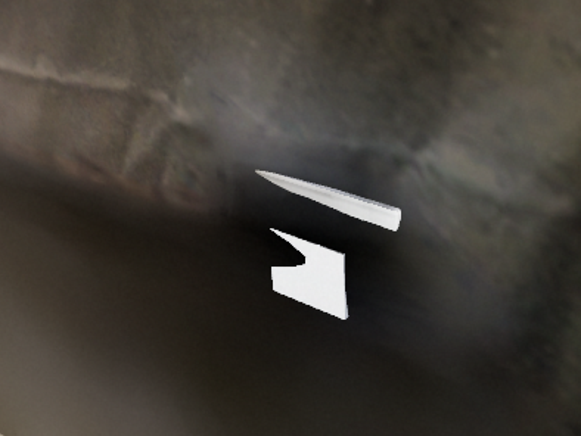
**Question:** Pixel (432,290) and pixel (39,46): how much farther off is the second one? Roughly is fine.
**Answer:** 11 cm

**Question:** What is the depth value of pixel (159,37)? Roughly is fine.
**Answer:** 59 cm

**Question:** Estimate depth: pixel (233,414). Roughly is fine.
**Answer:** 76 cm

**Question:** Along the viewing direction, how far away is pixel (2,376)? Roughly is fine.
**Answer:** 101 cm

**Question:** Which has more distance from the camera: pixel (65,286) or pixel (183,55)?
**Answer:** pixel (65,286)

